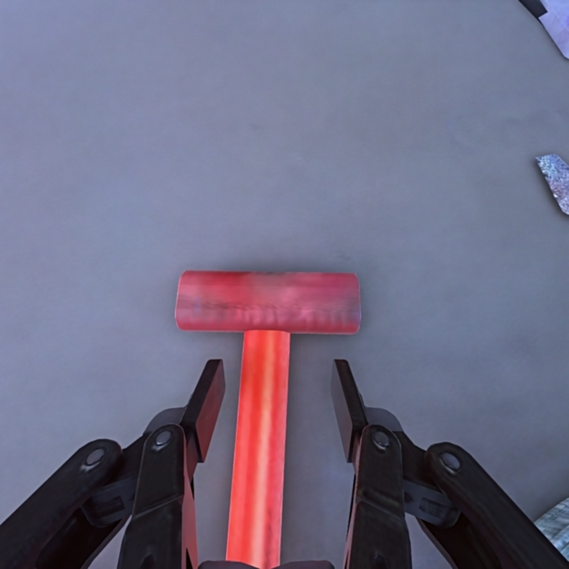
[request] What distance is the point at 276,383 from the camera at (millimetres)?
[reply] From where the picture was taken, the point at 276,383 is about 120 millimeters away.
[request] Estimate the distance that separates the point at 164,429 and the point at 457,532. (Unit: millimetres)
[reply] The Euclidean distance from the point at 164,429 to the point at 457,532 measures 96 millimeters.
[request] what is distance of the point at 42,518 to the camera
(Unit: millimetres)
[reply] From the viewpoint of this photo, the point at 42,518 is 54 millimeters away.
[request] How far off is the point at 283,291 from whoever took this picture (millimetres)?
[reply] The range from the camera to the point at 283,291 is 122 millimeters.
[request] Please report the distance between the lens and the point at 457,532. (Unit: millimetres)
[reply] In this image, the depth of the point at 457,532 is roughly 68 millimeters.
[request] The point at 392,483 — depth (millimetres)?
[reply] Relative to the camera, the point at 392,483 sits at a depth of 60 millimeters.
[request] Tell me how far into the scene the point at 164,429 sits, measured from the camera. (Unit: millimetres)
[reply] Relative to the camera, the point at 164,429 sits at a depth of 75 millimeters.
